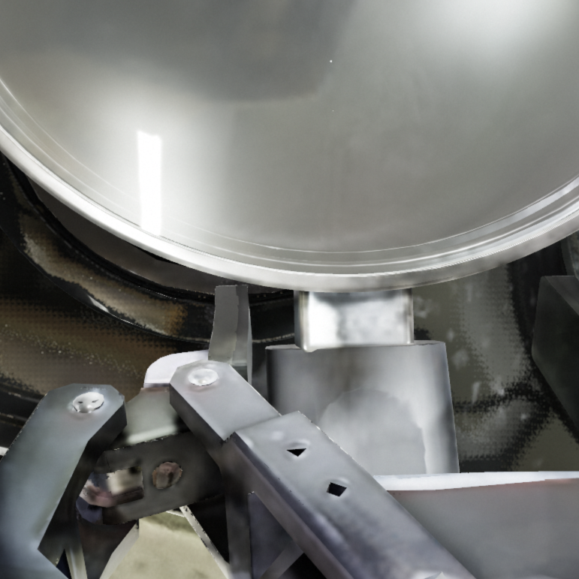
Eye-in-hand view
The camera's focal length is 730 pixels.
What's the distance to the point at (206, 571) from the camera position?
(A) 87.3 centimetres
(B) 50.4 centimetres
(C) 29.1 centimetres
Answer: (C) 29.1 centimetres
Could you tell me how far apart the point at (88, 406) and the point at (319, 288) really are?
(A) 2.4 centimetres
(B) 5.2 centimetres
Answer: (B) 5.2 centimetres
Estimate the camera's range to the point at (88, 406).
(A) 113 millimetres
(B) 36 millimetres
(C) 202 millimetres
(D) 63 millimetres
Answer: (A) 113 millimetres
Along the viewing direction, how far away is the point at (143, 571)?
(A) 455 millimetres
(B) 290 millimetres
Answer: (B) 290 millimetres
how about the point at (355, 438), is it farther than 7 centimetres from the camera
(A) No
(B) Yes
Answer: (B) Yes
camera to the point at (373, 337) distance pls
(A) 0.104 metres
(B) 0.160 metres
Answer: (B) 0.160 metres
